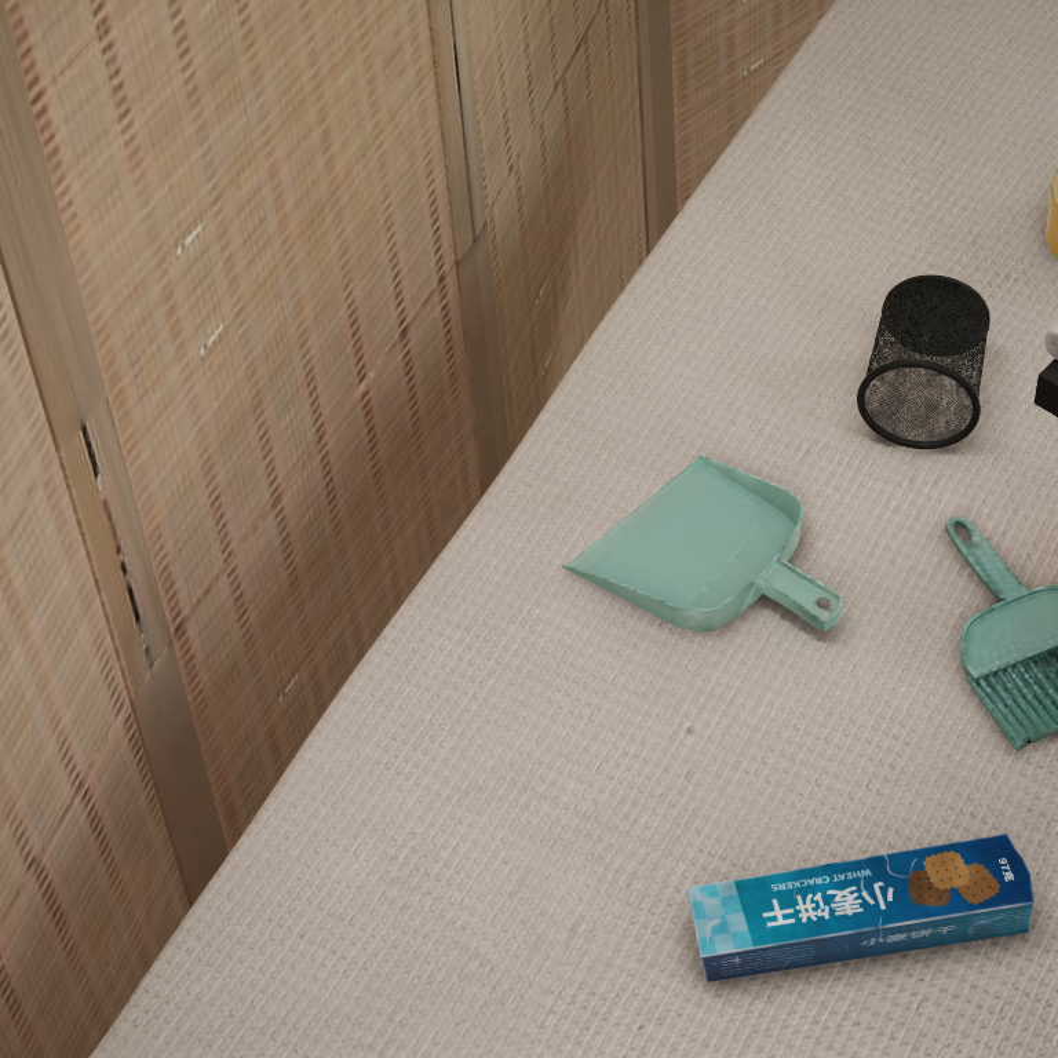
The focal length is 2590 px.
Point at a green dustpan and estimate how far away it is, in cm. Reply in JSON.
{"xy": [689, 544], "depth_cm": 185.8}
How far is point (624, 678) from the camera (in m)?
1.79
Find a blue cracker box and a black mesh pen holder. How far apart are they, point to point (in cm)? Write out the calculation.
Blue cracker box: pixel (729, 922), depth ≈ 161.5 cm
Black mesh pen holder: pixel (922, 301), depth ≈ 192.2 cm
Gap across the image ≈ 44.7 cm
Depth gap = 192.2 - 161.5 = 30.7 cm
Total distance = √(gap across the image² + depth gap²) = √(44.7² + 30.7²) = 54.2 cm
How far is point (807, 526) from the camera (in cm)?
186.3
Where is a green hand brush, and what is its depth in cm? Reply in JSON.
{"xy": [1018, 668], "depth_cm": 176.7}
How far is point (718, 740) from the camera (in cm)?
175.2
